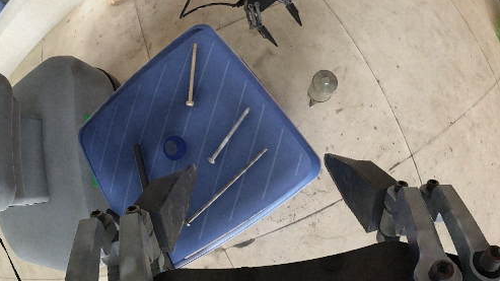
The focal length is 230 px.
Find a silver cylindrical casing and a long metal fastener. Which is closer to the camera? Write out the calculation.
Silver cylindrical casing: at (324, 90), depth ≈ 46.4 cm
Long metal fastener: at (265, 149), depth ≈ 20.9 cm
Compare the depths: 20.9 < 46.4
Closer: long metal fastener
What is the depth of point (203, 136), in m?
0.23
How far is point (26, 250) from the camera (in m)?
0.35
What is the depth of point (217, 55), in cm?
24.2
